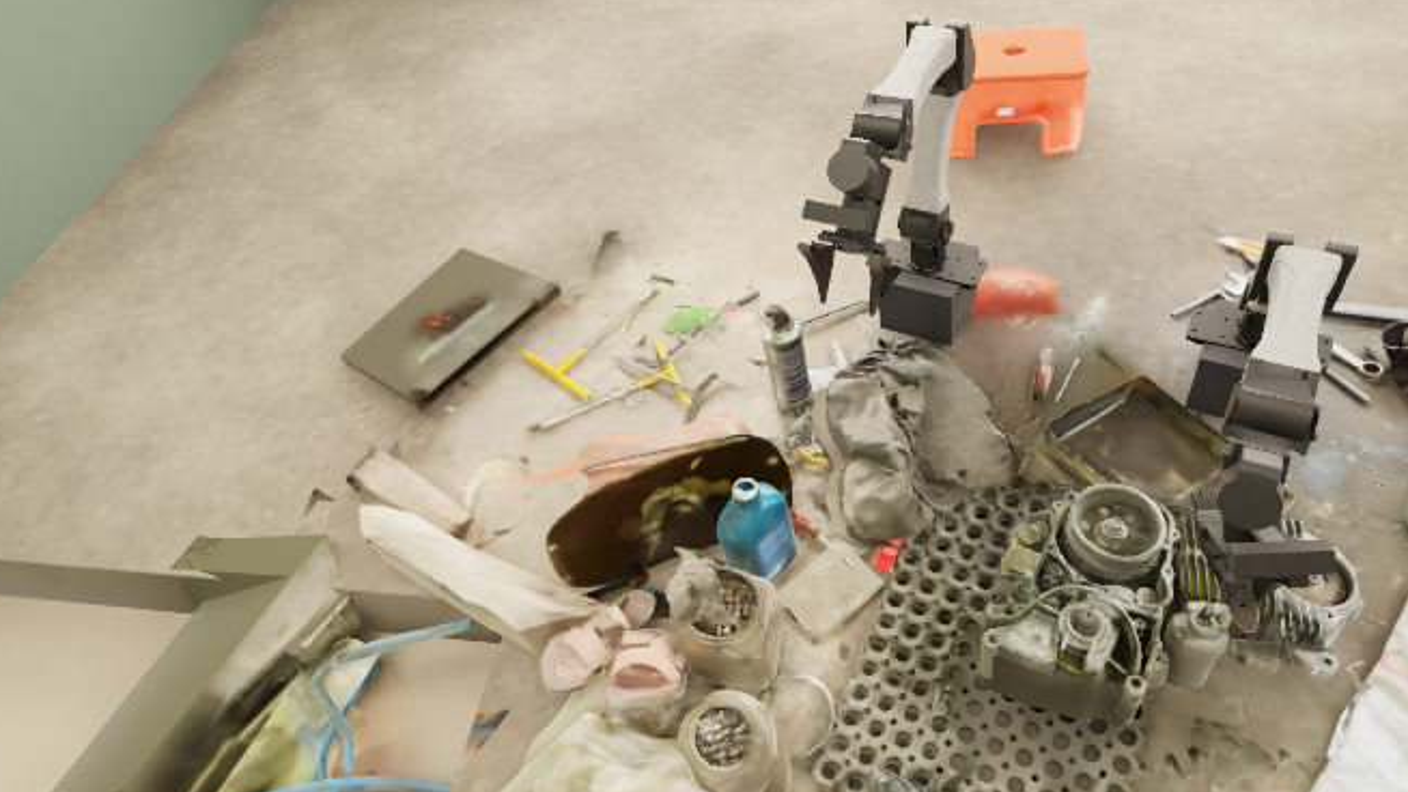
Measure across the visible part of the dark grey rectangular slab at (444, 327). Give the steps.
Physical size ≈ 37.7 cm
Edge pixels: (379, 384), (514, 268)
Apparent size = √((514 - 379)² + (384 - 268)²) = 178 px
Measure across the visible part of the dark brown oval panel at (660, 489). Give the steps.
Physical size ≈ 36.3 cm
Edge pixels: (547, 548), (763, 437)
Apparent size = √((763 - 547)² + (548 - 437)²) = 243 px
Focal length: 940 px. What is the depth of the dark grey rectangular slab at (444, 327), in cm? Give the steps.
Distance = focal length · physical size / apparent size = 940 · 37.7 / 178 = 199.1 cm
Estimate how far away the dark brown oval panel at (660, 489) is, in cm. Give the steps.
Distance = focal length · physical size / apparent size = 940 · 36.3 / 243 = 140.4 cm
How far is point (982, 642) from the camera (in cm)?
112.7
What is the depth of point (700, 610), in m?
1.279
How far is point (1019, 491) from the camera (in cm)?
149.0
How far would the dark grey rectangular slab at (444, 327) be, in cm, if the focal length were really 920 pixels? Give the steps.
Distance = focal length · physical size / apparent size = 920 · 37.7 / 178 = 194.9 cm
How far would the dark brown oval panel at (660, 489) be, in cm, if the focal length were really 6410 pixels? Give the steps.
Distance = focal length · physical size / apparent size = 6410 · 36.3 / 243 = 957.5 cm
